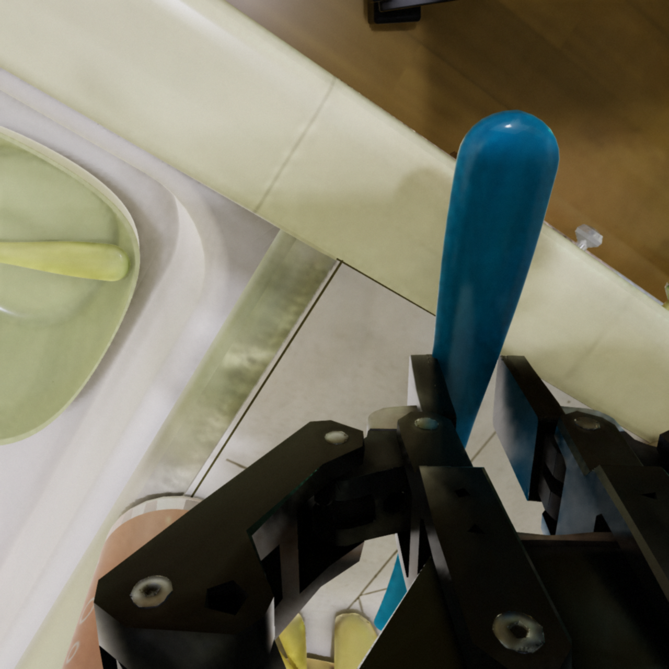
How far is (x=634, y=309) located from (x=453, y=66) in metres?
0.947

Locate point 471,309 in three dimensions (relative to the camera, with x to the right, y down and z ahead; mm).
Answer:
(34, -6, 155)

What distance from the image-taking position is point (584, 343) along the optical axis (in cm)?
27.7

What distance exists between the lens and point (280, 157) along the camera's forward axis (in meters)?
0.227

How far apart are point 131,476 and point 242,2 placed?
3.052ft

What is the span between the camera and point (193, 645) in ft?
0.256

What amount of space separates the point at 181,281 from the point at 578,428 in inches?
10.19

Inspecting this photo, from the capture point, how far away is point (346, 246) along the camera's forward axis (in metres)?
0.248

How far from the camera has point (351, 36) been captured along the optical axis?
1.052 meters

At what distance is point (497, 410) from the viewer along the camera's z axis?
0.169 m

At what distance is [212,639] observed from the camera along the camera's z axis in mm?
77

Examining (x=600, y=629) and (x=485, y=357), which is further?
(x=485, y=357)

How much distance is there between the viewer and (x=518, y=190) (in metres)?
0.140

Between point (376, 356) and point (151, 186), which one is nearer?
point (376, 356)

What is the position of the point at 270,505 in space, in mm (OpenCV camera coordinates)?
(-10, 28, 101)

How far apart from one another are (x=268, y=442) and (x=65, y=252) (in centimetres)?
18.0

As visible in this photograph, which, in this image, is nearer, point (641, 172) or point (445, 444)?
point (445, 444)
